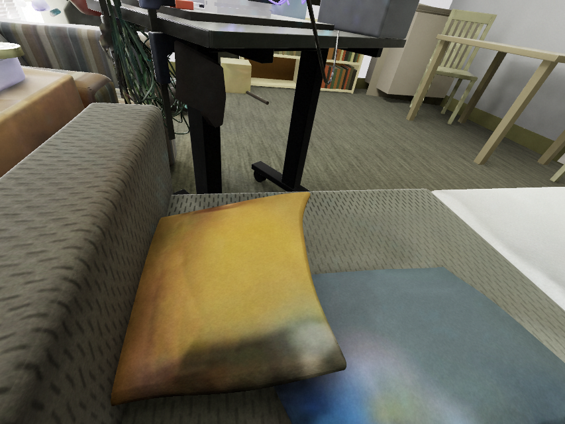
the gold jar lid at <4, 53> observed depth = 0.32 metres.
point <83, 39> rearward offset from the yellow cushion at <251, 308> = 0.71 metres.
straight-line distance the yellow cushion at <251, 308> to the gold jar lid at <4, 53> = 0.46 metres.
